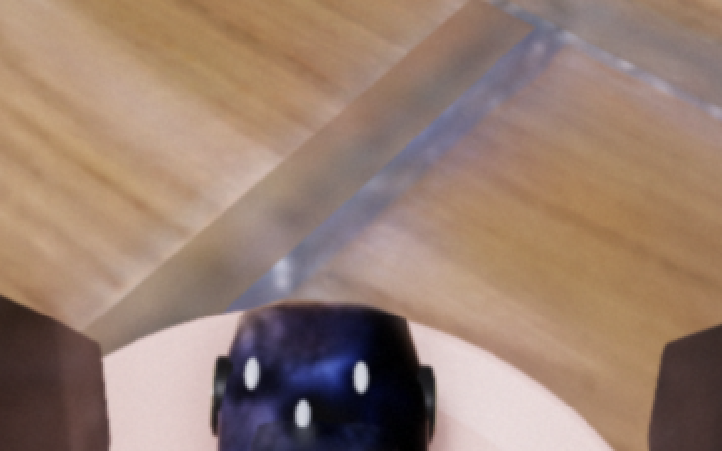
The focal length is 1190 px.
1. What's the distance to the point at 525,430 from the camera position in centimetres?
16.7
2. What's the distance to the point at 485,20 from the camera position in centimetres?
23.7
3. What's the distance to the point at 202,84 from the camera position in centimetres?
21.9
4. What's the distance to the point at 649,70 from the camera position in centimetres?
23.1
5. What's the distance to the point at 44,12 from the camera position in centimetres?
22.9
6. What's the distance to the point at 679,353 from the camera position in centimetres?
10.1
7. Guess how far the point at 390,32 is from the lens. In centimetres, please.
23.3
